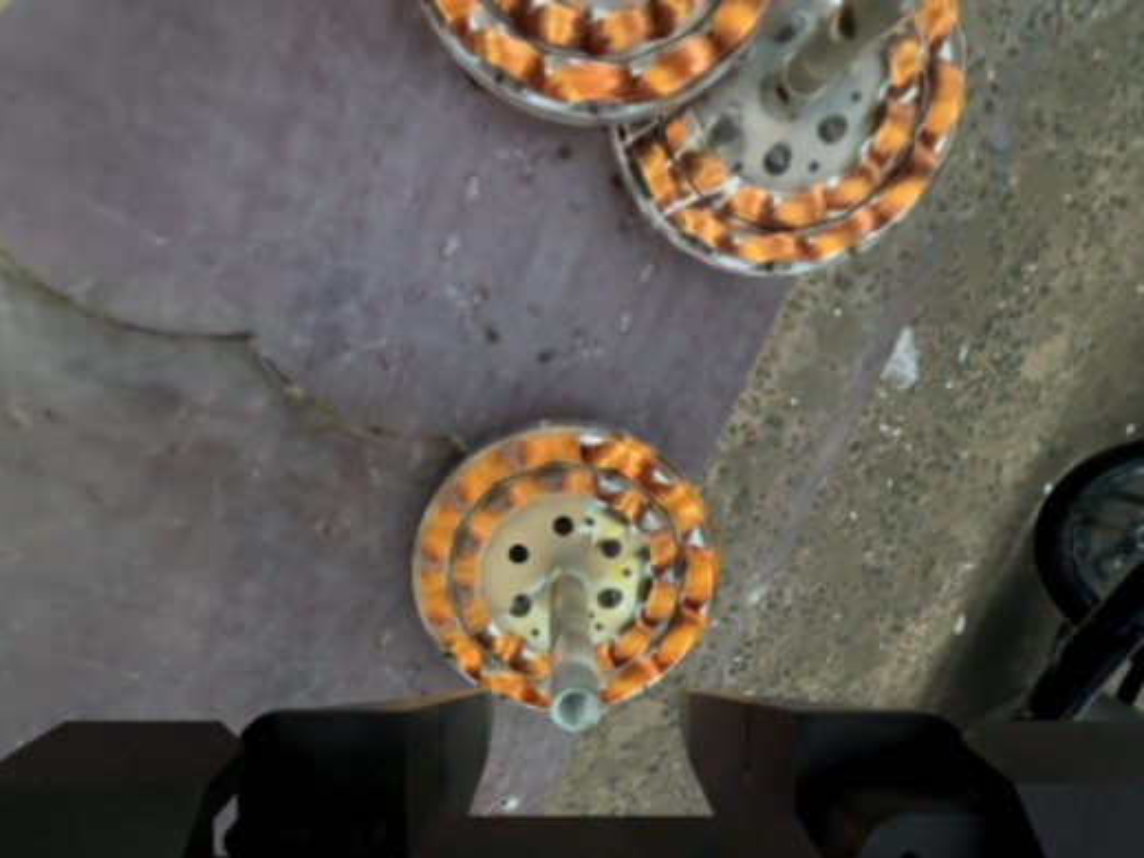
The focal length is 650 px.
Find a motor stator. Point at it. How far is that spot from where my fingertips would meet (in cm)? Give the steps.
Where the fingertips would meet: pixel (585, 702), depth ≈ 18.1 cm
Motor stator: pixel (569, 464), depth ≈ 25.4 cm
Forward = object depth - fingertip depth = 25.4 - 18.1 = 7.3 cm
Right of the fingertips ≈ -0.4 cm
Down from the fingertips ≈ -6.3 cm
Straight-line distance = √(forward² + right² + down²) = √(7.3² + (-0.4)² + (-6.3)²) = 9.7 cm
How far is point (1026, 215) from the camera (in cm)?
147.9
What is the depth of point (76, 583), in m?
0.243
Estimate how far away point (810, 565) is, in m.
1.609
